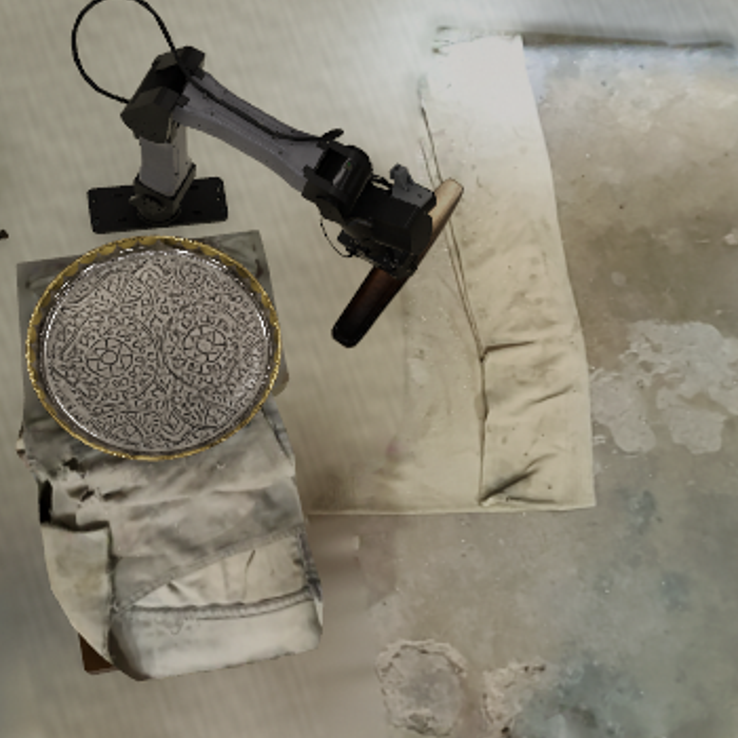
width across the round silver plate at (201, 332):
0.31 m.
